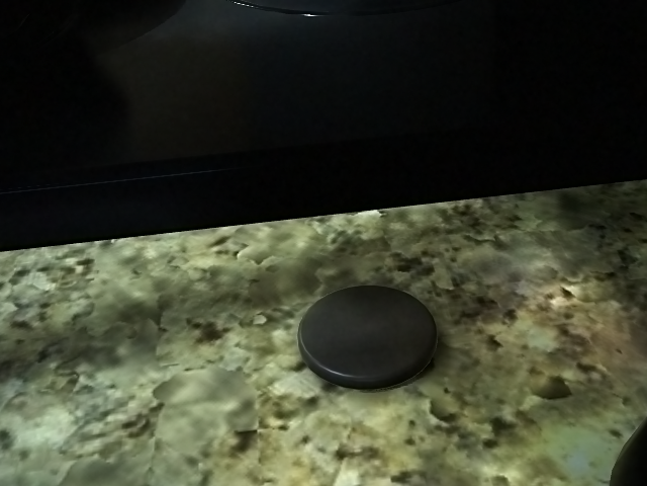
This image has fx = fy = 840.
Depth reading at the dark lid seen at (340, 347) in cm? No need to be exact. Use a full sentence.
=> Measured from the camera, the dark lid seen at (340, 347) is 28cm away.
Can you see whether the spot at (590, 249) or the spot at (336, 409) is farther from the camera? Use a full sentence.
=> Between the spot at (590, 249) and the spot at (336, 409), the more distant from the lens is the spot at (590, 249).
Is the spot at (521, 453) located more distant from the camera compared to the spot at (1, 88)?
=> No
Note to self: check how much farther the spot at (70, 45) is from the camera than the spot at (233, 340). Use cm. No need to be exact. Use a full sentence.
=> The depth of the spot at (70, 45) minus the depth of the spot at (233, 340) comes out to 20cm.
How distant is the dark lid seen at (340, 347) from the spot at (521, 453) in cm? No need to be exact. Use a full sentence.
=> Taking depth into account, the spot at (521, 453) and the dark lid seen at (340, 347) are 7cm apart.
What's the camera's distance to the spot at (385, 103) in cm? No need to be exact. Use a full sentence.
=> The camera sees the spot at (385, 103) at a depth of 41cm.
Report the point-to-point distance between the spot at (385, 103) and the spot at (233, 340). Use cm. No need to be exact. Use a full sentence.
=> The estimated distance from the spot at (233, 340) to the spot at (385, 103) is 16cm.
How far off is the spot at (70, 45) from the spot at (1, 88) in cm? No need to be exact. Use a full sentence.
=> In the real scene, the spot at (1, 88) and the spot at (70, 45) are separated by 6cm, point to point.
